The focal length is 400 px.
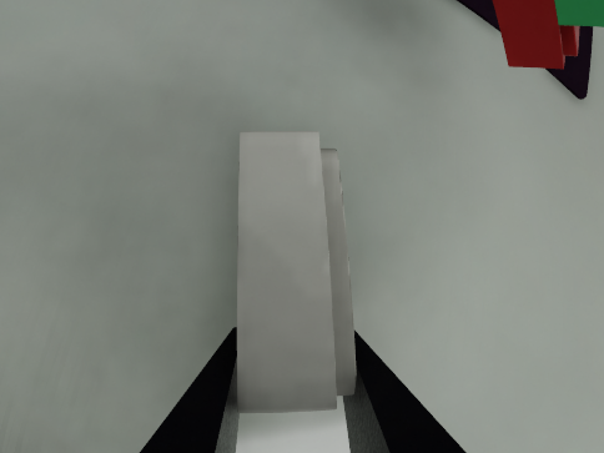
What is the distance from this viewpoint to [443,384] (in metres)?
0.170

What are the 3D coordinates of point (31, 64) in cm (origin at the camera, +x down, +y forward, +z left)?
(-8.0, 15.2, 13.4)

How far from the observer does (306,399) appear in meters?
0.071

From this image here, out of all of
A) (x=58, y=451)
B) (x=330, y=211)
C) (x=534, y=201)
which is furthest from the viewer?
(x=534, y=201)

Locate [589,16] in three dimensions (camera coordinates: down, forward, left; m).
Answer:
(-0.056, 0.078, -0.081)

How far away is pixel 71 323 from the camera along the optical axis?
14.6 centimetres

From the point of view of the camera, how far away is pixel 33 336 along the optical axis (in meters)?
0.142

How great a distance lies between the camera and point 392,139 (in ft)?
0.580

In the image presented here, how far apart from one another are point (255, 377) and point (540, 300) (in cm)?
17.6

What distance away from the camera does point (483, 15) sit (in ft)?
0.630

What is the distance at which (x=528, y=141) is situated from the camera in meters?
0.191

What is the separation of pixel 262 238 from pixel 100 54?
0.143m

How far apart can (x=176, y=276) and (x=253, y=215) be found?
8.6 cm

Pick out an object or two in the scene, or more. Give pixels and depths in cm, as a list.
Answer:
- white toy brick (287,253): 8.2 cm

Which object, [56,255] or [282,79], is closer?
[56,255]

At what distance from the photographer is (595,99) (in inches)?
8.12

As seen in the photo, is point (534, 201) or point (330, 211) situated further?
point (534, 201)

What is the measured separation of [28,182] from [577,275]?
28.9 cm
